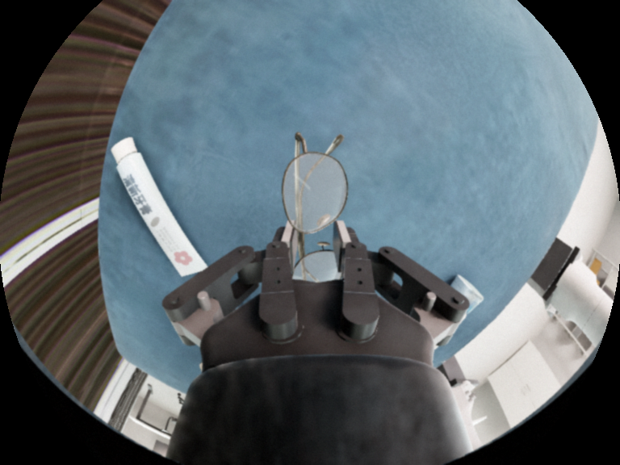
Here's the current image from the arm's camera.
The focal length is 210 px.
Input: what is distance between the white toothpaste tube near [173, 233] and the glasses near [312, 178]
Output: 18.0 centimetres.
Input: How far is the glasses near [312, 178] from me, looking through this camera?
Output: 13.0 centimetres.
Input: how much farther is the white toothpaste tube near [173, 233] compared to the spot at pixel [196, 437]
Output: 19.1 centimetres.
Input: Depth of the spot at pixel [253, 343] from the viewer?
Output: 6.1 centimetres.
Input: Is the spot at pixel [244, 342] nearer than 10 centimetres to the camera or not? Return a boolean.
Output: True
